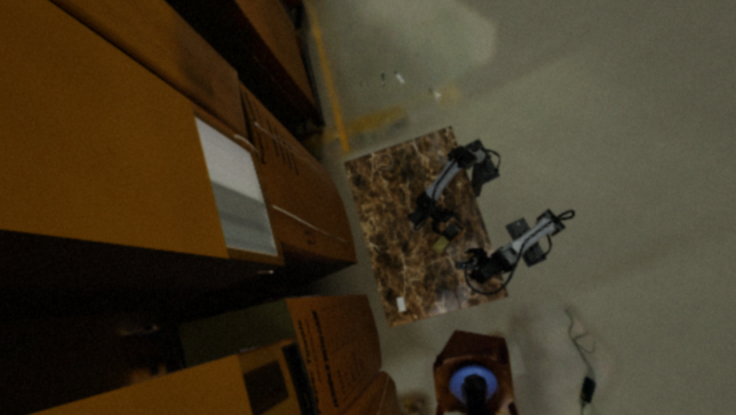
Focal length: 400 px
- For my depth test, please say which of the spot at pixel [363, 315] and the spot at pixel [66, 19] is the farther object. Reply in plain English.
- Comparing the spot at pixel [363, 315] with the spot at pixel [66, 19], the object at greater depth is the spot at pixel [363, 315].
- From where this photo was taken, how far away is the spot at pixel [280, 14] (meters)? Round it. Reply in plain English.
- The picture puts the spot at pixel [280, 14] at a depth of 2.7 m.
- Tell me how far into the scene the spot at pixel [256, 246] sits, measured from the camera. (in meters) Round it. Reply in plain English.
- The camera sees the spot at pixel [256, 246] at a depth of 1.3 m.
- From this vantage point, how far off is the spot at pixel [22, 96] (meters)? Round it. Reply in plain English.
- The scene depth at the spot at pixel [22, 96] is 0.7 m.
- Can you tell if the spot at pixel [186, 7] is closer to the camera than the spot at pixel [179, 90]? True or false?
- false
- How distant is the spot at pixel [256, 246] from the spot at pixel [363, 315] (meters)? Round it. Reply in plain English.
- In the real scene, the spot at pixel [363, 315] and the spot at pixel [256, 246] are separated by 1.3 m, point to point.
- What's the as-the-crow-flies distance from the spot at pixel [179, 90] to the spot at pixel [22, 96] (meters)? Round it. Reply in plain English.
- The estimated distance from the spot at pixel [22, 96] to the spot at pixel [179, 90] is 0.5 m.
